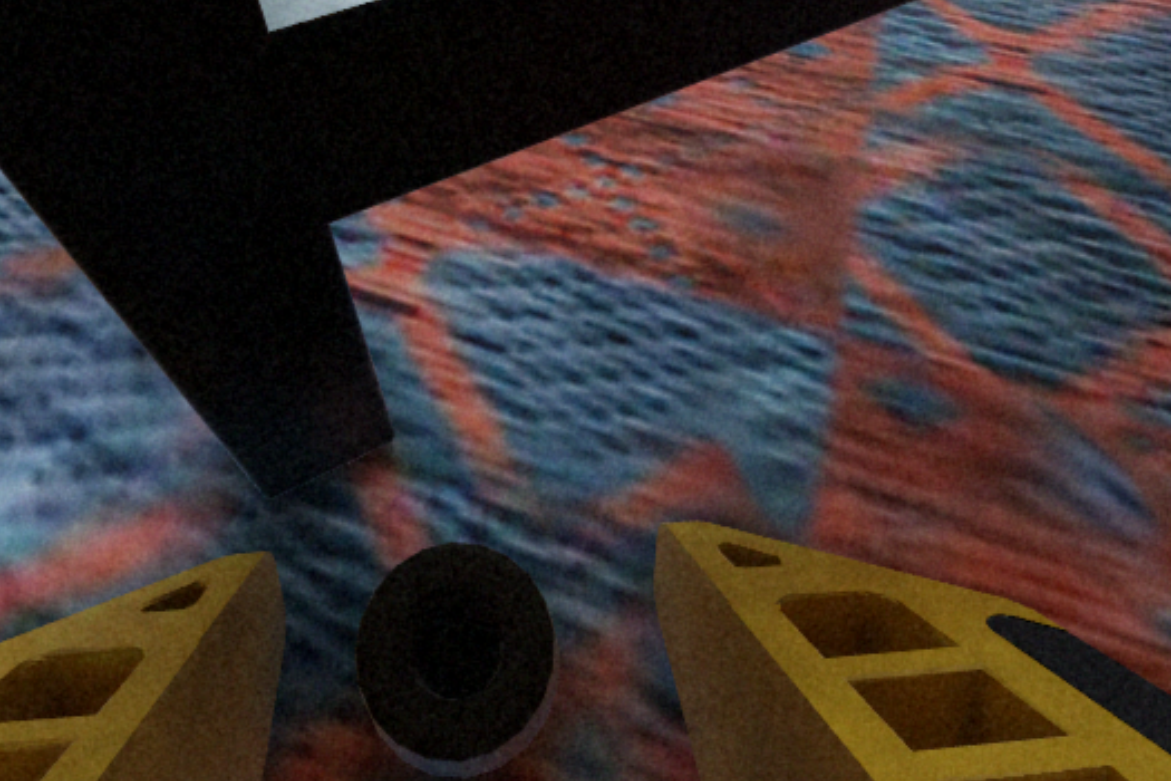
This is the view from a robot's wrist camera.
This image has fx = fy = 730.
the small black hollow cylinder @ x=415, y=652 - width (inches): 0.9
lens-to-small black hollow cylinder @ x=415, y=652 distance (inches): 3.5
